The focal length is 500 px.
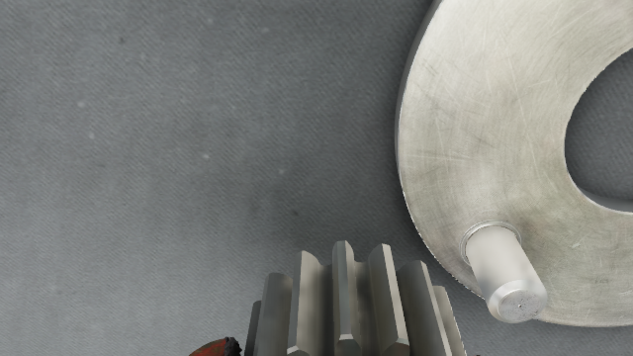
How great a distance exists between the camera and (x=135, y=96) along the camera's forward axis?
135 millimetres

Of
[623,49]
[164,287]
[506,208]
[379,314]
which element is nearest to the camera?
[379,314]

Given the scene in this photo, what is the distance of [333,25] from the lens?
0.12 m

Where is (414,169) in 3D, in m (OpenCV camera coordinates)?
(0.026, -0.002, 0.135)

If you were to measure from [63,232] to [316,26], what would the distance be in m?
0.10

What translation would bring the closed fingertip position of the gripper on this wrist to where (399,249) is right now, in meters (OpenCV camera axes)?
(0.019, -0.017, 0.059)

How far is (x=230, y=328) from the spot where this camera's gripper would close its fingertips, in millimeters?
86

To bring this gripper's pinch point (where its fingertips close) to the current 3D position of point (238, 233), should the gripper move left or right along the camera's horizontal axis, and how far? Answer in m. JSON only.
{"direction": "left", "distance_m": 0.031}

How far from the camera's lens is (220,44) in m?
0.13

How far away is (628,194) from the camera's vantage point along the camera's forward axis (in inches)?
5.77

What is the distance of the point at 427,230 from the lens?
144mm

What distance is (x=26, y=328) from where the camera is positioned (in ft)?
0.58

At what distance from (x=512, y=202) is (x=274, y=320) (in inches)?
3.19

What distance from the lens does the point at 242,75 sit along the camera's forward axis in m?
0.13

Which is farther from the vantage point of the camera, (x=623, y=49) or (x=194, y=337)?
(x=194, y=337)

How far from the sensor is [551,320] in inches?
6.28

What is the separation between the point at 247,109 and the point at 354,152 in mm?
32

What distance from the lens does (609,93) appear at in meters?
0.13

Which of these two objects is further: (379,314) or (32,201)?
(32,201)

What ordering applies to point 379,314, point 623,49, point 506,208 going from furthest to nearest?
point 506,208 → point 623,49 → point 379,314

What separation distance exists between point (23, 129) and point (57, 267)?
49 mm

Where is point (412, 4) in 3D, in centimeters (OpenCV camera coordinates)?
(2.4, -4.2, 12.2)

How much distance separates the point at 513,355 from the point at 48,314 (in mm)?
164

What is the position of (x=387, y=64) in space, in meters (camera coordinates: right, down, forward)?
(0.018, -0.029, 0.129)
